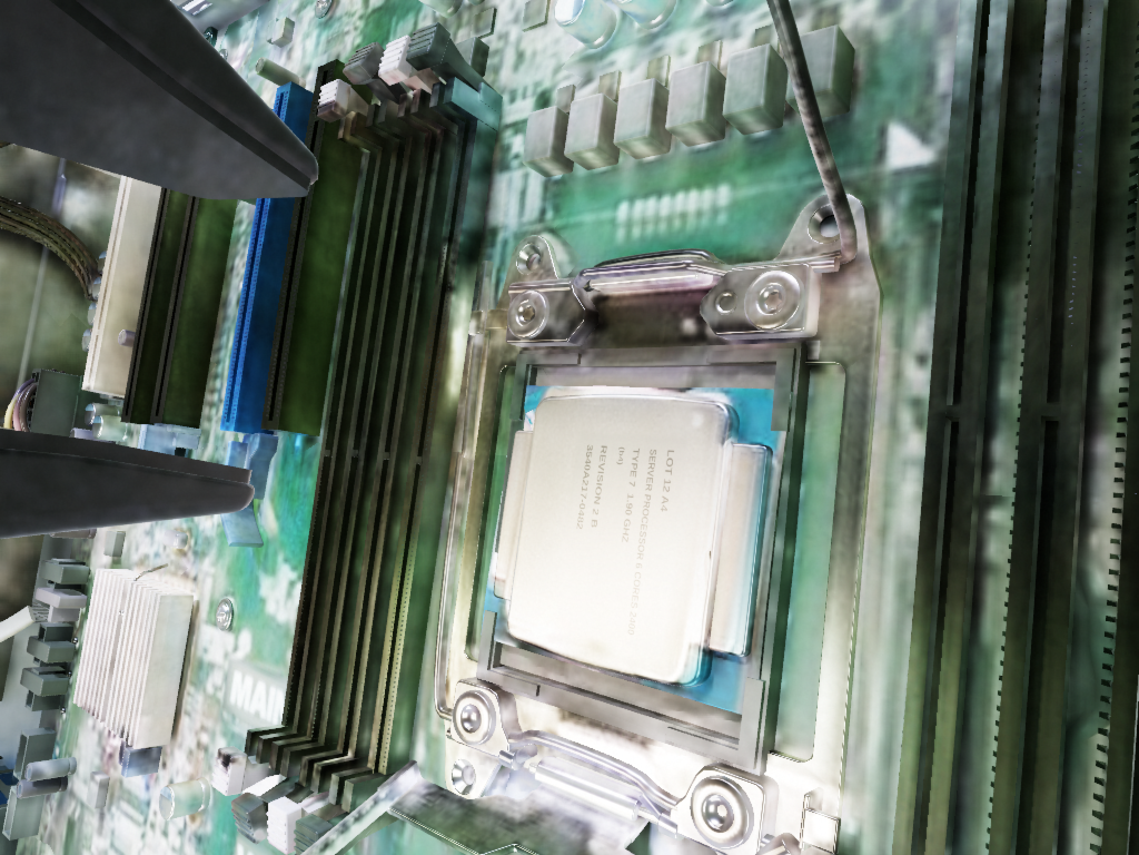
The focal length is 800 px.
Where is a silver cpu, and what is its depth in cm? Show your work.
Location: (669, 567)
Opposite edges: (618, 677), (651, 387)
Apparent size = sqrt((651 - 618)**2 + (677 - 387)**2) = 292 px
Real size ~ 4.4 cm
Depth = focal length * real size / apparent size = 800 * 4.4 / 292 = 12.1 cm
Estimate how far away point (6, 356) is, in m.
0.266
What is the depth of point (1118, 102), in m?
0.096
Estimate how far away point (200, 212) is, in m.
0.227
